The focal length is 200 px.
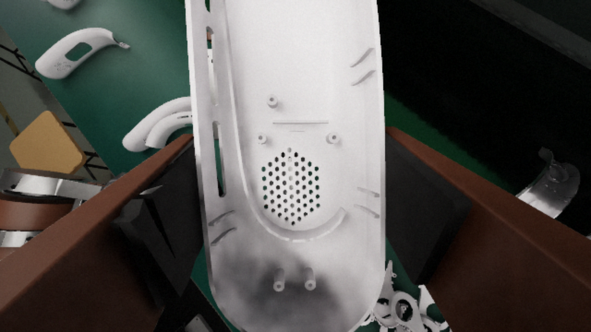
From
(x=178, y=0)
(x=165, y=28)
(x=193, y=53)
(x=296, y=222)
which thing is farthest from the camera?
(x=178, y=0)

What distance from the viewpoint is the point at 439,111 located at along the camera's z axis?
0.39 meters

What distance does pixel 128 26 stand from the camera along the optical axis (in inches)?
19.53

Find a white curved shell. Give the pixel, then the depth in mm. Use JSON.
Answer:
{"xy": [331, 96], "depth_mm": 70}

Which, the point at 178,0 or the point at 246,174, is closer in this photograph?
the point at 246,174

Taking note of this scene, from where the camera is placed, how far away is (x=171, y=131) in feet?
1.33

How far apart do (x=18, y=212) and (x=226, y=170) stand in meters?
0.30

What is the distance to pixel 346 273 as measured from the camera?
7.1cm

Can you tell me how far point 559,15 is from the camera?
39.0 cm

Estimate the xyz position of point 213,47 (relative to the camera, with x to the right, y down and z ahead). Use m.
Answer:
(-0.026, -0.038, 0.063)

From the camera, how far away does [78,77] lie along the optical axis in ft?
1.60

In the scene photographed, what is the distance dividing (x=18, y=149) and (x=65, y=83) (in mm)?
738

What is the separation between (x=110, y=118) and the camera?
0.46 meters

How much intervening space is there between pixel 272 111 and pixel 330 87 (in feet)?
0.07

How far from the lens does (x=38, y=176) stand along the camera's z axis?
0.21m

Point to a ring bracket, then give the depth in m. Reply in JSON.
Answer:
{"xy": [414, 326], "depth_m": 0.294}

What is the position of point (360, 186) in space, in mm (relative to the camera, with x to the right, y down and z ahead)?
(22, 7, 65)

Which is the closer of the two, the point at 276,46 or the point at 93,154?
the point at 276,46

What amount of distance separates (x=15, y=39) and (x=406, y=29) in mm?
1023
